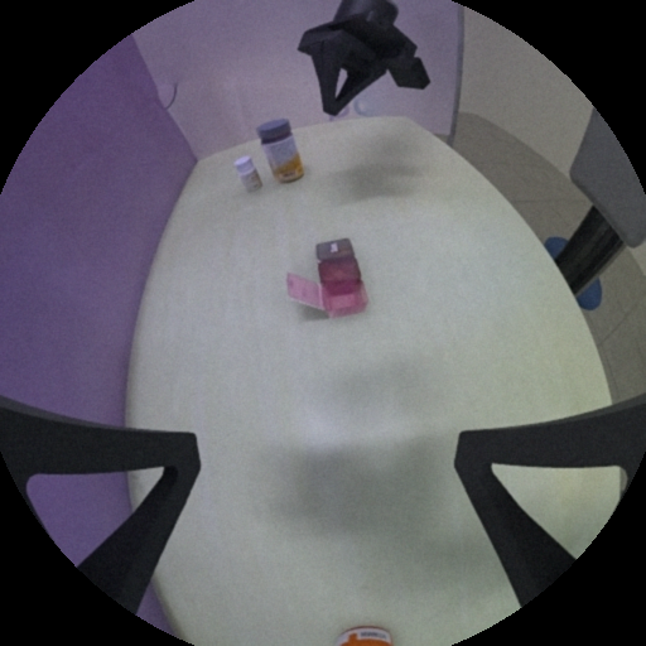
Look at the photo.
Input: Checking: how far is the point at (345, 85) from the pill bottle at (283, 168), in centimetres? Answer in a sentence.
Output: The point at (345, 85) and the pill bottle at (283, 168) sit about 19.0 centimetres from each other.
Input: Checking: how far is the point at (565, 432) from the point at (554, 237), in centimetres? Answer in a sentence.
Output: The point at (565, 432) and the point at (554, 237) sit about 103.0 centimetres from each other.
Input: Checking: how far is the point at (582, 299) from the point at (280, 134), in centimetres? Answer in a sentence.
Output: The point at (582, 299) and the point at (280, 134) sit about 93.8 centimetres from each other.
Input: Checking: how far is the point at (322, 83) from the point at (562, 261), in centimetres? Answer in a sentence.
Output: The point at (322, 83) and the point at (562, 261) sit about 59.0 centimetres from each other.
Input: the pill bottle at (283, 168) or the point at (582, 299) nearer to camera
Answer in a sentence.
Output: Measured from the camera, the closer of the pill bottle at (283, 168) and the point at (582, 299) is the pill bottle at (283, 168).
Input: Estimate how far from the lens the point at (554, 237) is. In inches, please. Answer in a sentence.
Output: The point at (554, 237) sits 21.8 inches from the camera.
